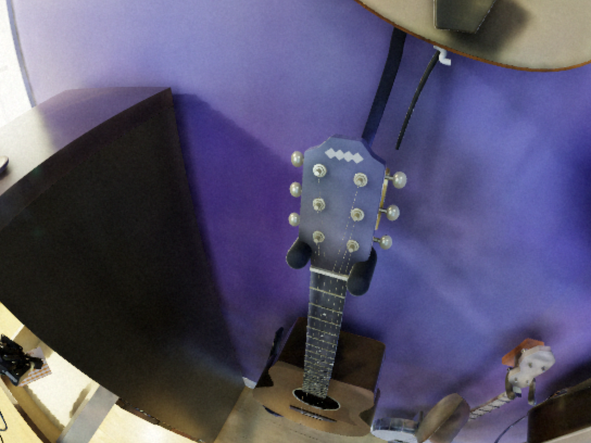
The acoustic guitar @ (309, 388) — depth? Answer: 56.8 cm
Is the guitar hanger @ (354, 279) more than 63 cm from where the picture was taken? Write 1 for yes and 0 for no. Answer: 0
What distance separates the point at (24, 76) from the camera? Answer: 55.2 cm
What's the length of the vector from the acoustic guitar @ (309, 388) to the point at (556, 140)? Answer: 63.0 cm
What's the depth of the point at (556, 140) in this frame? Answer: 26.1 cm
